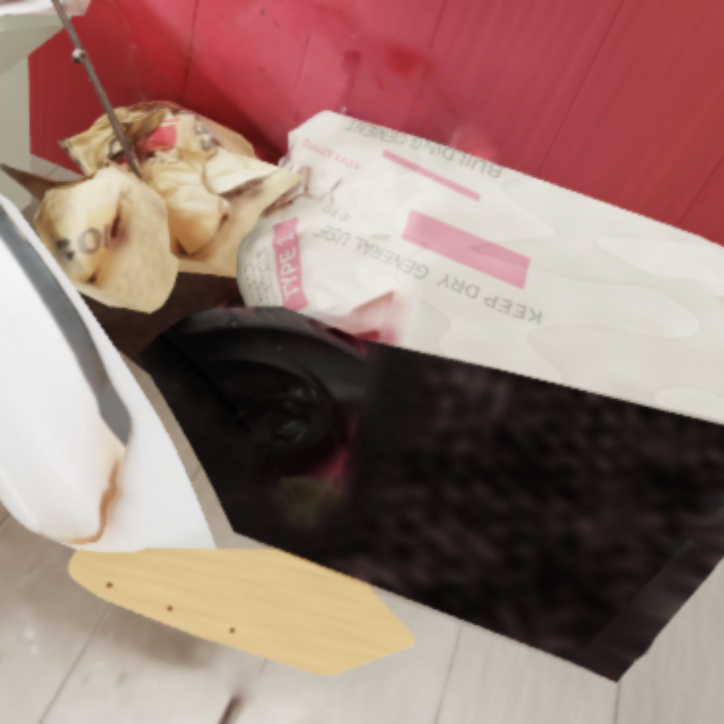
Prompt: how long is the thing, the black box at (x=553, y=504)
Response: My estimate is 64.8cm.

